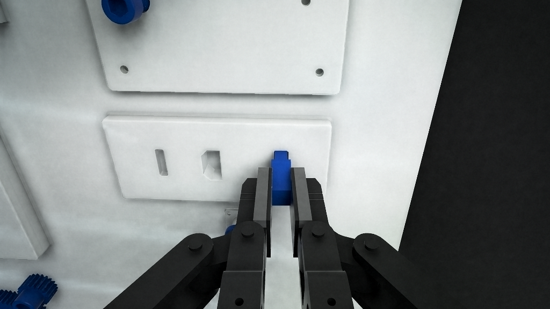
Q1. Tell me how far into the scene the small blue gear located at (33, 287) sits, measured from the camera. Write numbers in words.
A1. two hundred thirty-four millimetres

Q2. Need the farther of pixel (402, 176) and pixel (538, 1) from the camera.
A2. pixel (402, 176)

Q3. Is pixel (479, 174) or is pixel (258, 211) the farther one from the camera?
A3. pixel (479, 174)

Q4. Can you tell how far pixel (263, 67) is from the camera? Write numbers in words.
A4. one hundred fifty millimetres

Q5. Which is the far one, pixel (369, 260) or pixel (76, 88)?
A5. pixel (76, 88)

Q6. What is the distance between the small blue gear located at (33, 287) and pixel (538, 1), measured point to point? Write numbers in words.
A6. three hundred thirty-eight millimetres

